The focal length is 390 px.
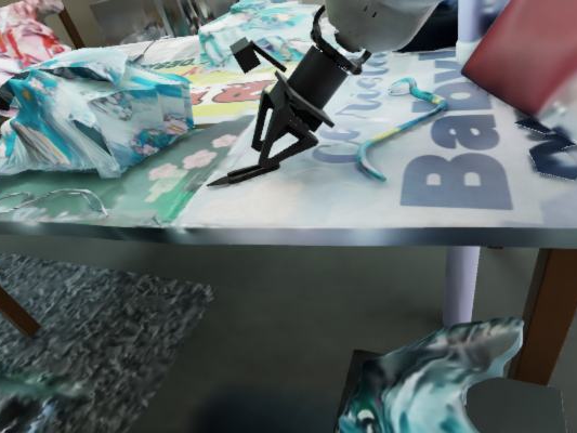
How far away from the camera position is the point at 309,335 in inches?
49.30

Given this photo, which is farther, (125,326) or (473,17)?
(125,326)

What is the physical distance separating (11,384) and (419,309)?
1.40 m

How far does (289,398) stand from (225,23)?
1004mm

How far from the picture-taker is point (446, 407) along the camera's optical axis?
1.485 ft

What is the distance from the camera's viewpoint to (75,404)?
124.3 centimetres

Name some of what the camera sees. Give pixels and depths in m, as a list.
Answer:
- flat navy scrap [543,161]: 0.421 m
- light blue floral garment [78,68]: 0.570 m

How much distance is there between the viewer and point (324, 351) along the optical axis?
1195 mm

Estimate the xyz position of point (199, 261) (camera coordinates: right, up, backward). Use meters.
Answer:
(-0.372, -0.189, -1.648)

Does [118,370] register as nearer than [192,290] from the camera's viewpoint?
Yes

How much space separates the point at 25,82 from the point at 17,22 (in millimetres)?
1057

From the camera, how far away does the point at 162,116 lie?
659mm

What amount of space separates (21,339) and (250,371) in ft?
3.17

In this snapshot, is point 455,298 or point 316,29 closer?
point 316,29

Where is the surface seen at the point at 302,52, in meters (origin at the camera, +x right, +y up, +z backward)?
(0.032, 0.373, -0.887)

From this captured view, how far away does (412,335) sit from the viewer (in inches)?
46.15

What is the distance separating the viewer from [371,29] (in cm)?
35.6

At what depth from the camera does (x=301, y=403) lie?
42.78 inches
